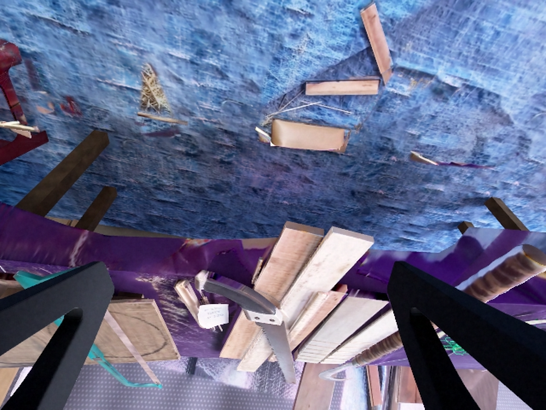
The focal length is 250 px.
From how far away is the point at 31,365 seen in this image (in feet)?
1.718

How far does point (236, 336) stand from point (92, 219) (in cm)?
67.3

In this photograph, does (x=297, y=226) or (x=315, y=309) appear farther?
(x=315, y=309)

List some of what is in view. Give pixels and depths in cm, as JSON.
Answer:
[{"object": "long brown rod", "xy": [507, 278], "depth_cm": 32.6}, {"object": "long pale plank", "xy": [321, 277], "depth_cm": 36.4}, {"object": "brown wooden board", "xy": [130, 315], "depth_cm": 41.7}, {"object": "pale slat", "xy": [364, 306], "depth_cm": 43.0}, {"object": "hand saw", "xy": [226, 286], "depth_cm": 39.2}, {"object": "tan block", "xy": [311, 131], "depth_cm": 78.6}]

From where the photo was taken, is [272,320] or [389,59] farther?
[389,59]

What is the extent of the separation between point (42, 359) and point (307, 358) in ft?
2.332

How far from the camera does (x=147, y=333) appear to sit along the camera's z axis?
1.509ft

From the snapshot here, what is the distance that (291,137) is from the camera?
79.7 centimetres

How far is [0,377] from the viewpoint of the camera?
0.832m

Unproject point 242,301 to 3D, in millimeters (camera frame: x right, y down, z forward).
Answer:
(-49, 156, 414)

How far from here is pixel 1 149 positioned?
2.314 ft

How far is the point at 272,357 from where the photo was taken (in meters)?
0.661

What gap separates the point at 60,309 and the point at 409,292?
100 millimetres

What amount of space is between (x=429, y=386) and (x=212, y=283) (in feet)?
1.170

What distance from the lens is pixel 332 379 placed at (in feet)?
2.798

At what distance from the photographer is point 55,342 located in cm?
7.3

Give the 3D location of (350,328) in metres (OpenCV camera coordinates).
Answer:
(0.153, 0.245, 0.505)

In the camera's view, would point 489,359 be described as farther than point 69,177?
No
